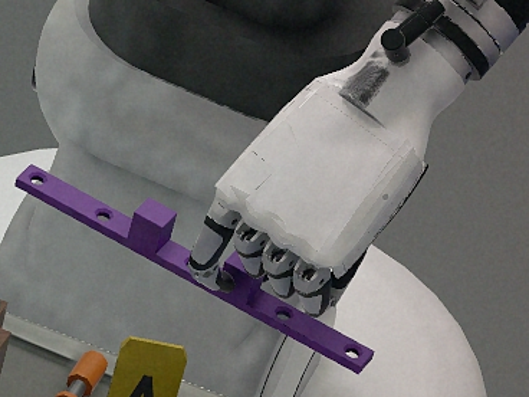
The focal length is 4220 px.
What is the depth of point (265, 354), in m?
2.824
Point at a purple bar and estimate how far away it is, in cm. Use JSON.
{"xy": [150, 238], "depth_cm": 222.7}
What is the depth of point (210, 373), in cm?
282.7
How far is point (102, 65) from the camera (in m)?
2.769
